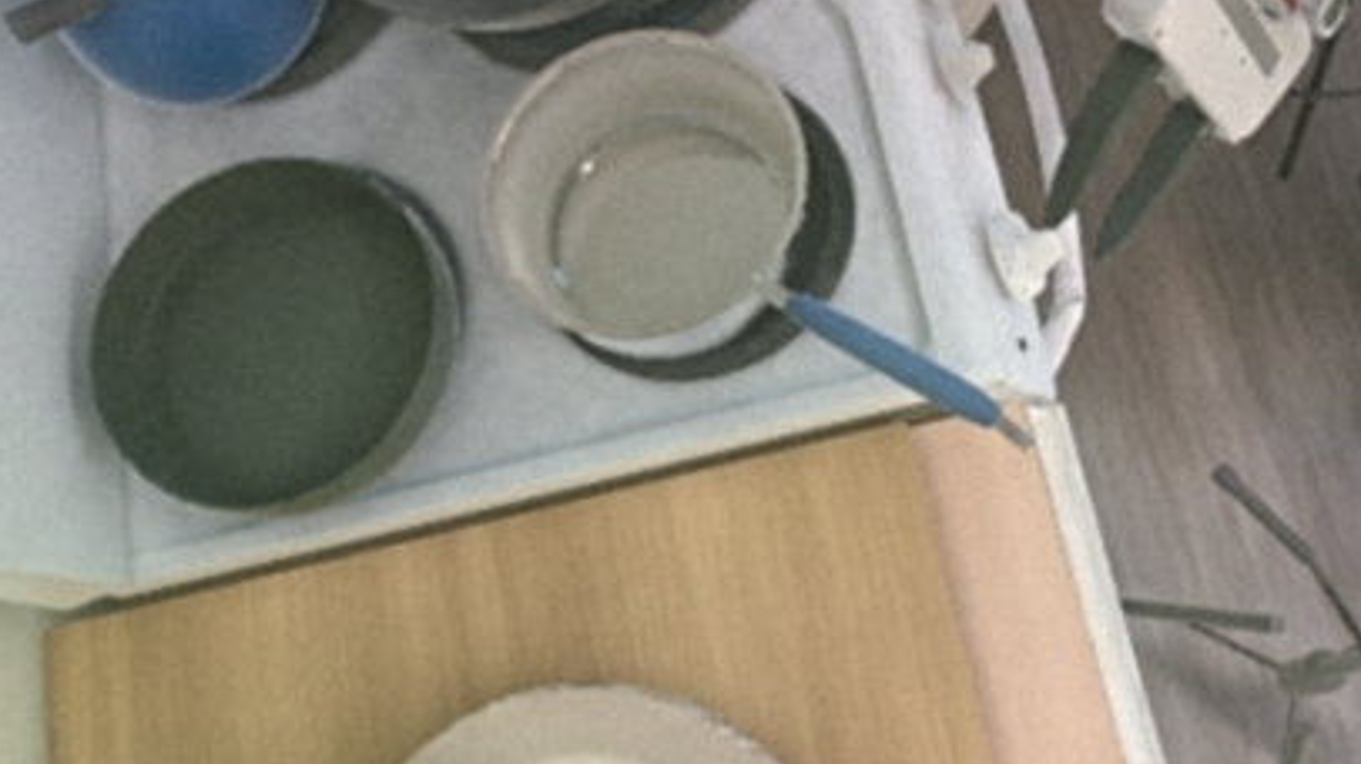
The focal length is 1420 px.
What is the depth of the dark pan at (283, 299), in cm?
77.4
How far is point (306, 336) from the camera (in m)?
0.807
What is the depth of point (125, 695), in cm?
81.1
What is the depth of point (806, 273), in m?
0.794
